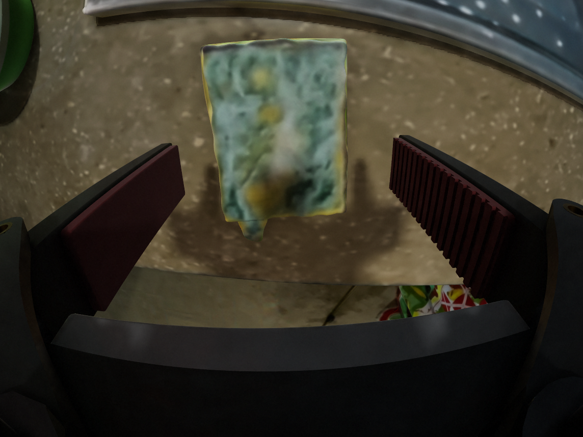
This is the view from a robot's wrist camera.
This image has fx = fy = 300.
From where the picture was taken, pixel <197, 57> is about 6 inches away.
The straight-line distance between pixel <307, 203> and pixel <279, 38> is 3 inches.
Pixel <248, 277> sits 10 inches from the camera.
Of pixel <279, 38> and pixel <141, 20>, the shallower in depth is pixel <279, 38>.
